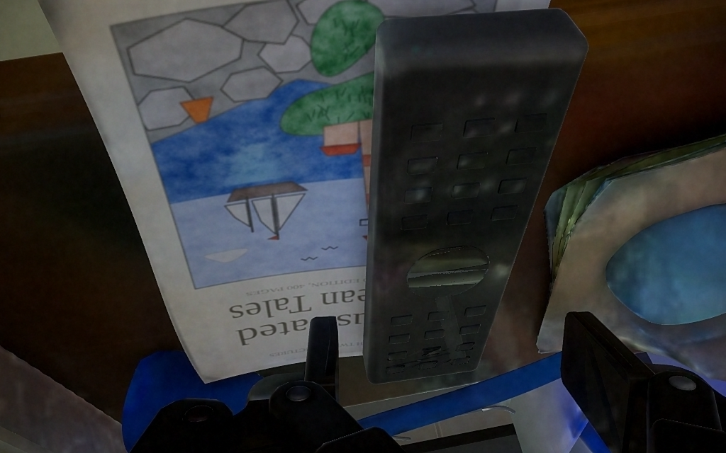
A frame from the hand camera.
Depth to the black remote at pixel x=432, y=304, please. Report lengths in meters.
0.219 meters
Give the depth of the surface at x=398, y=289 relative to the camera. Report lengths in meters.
0.208 meters
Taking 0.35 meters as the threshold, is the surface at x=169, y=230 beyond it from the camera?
no
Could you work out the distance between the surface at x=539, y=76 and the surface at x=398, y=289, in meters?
0.091 meters
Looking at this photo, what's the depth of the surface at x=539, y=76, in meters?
0.148 meters
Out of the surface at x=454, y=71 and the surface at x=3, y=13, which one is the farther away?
the surface at x=3, y=13
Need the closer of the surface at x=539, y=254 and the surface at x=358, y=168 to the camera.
the surface at x=358, y=168
